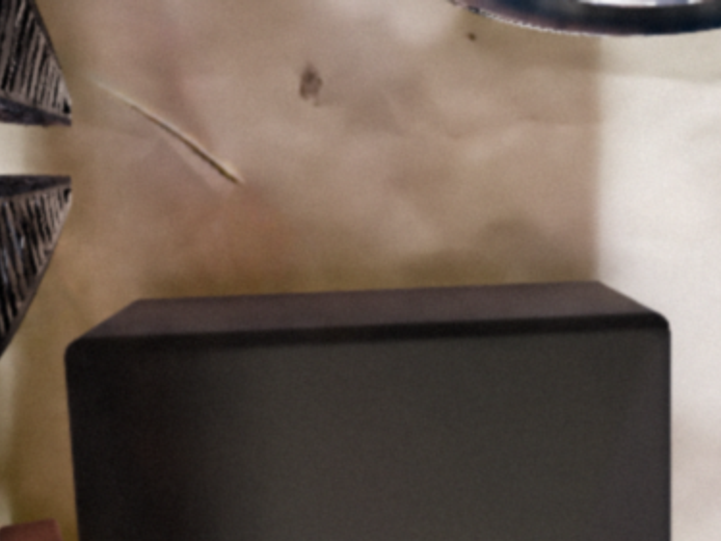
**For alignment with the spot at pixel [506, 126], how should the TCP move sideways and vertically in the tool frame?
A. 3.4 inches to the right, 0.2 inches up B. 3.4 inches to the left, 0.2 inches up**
A.

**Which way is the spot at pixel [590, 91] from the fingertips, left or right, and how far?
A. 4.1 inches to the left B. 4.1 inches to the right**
B.

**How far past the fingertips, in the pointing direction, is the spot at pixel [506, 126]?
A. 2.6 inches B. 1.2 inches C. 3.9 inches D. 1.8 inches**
B.

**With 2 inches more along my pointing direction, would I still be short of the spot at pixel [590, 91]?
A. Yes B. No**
B.

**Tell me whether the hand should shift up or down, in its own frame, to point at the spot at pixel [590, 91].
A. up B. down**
A.

